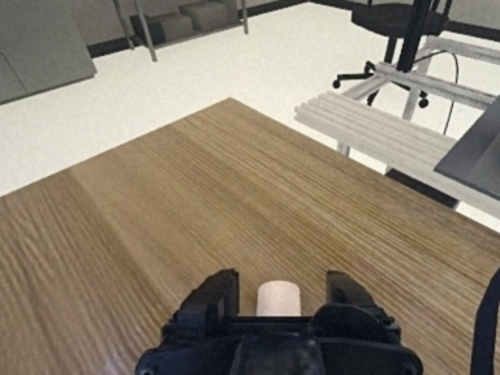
Which of the point at (x=401, y=259) and the point at (x=460, y=240) is closer to the fingertips of the robot arm? Answer in a sentence. -> Between the point at (x=401, y=259) and the point at (x=460, y=240), my fingertips are closest to the point at (x=401, y=259).
How far to the left or right of where the gripper is pointing is the point at (x=121, y=326) in inches? Answer in a sentence. -> The side offset from the fingertips to the point at (x=121, y=326) works out to 4.4 inches left.
Quick check: fingertips to the point at (x=121, y=326), along the approach axis, how far in inches? Answer in a sentence. -> In the pointing direction, the distance still to close between the jaws and the point at (x=121, y=326) is 1.2 inches.
by how far is the point at (x=121, y=326) above or below the gripper axis in the wrist cam image
Report lengths in inches. Answer in a sentence. -> Measured in the wrist cam image, the point at (x=121, y=326)'s vertical distance from the end effector's aim line is 1.5 inches down.
